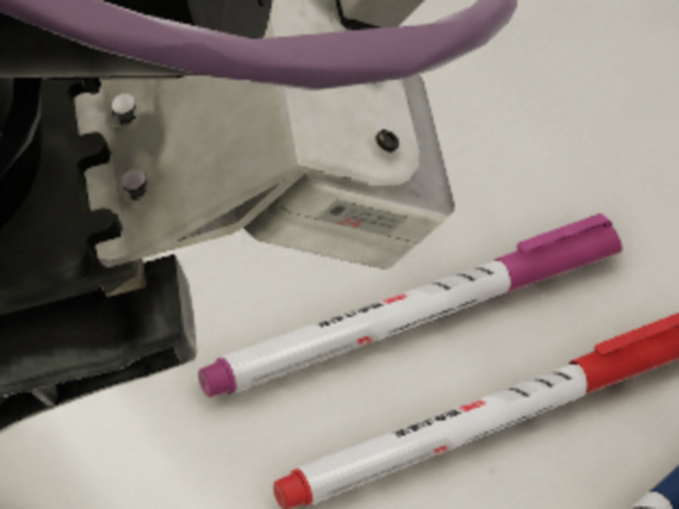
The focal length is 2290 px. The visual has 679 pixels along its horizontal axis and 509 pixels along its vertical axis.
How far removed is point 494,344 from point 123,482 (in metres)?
0.122

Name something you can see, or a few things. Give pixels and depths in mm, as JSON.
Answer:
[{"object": "purple pen cap", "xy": [531, 264], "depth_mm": 690}, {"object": "red pen cap", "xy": [604, 369], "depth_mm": 674}]

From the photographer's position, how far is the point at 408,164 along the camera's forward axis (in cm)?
48.2

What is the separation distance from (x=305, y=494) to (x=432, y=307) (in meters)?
0.075

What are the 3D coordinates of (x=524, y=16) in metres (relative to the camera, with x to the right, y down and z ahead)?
(0.061, -0.079, 0.760)

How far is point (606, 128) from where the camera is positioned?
739 mm

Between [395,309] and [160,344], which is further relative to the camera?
[395,309]

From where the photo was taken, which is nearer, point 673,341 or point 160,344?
point 160,344

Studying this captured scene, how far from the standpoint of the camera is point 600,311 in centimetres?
69.9

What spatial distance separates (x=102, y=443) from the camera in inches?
25.33

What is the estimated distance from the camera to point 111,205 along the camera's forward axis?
48.7 cm

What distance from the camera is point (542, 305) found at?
69.6 centimetres

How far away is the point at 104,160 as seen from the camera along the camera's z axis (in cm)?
49.5

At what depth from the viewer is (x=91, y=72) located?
40.9 cm

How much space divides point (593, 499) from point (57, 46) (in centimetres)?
30.8

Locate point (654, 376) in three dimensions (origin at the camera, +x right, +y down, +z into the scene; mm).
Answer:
(95, 37, 689)

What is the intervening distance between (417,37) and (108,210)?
4.87 inches
